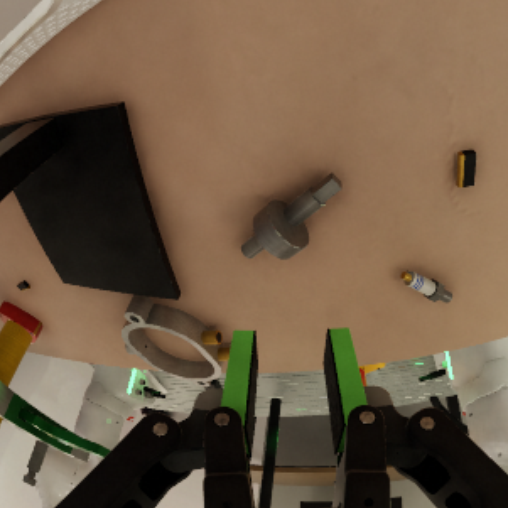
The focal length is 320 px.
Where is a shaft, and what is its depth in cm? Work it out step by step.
Location: (284, 221)
Endpoints: (273, 199), (308, 234)
Size in the image = √((308 - 273)² + (234 - 199)²) = 49 px
Physical size ≈ 3.2 cm
Distance from the camera = focal length × physical size / size in the image = 320 × 3.2 / 49 = 20.9 cm
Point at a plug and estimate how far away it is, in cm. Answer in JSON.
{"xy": [427, 287], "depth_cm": 23.3}
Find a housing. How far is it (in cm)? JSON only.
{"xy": [157, 358], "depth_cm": 34.7}
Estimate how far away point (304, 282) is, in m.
0.26
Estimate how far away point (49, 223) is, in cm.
23.2
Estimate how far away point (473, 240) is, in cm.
21.8
